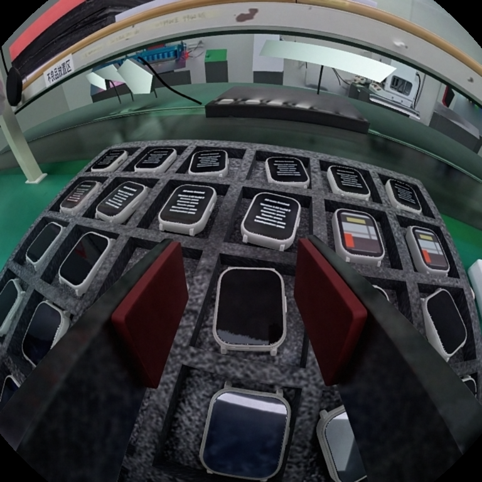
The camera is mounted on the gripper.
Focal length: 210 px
Width-wise, the smartwatch at (259, 329) comes in at 38mm.
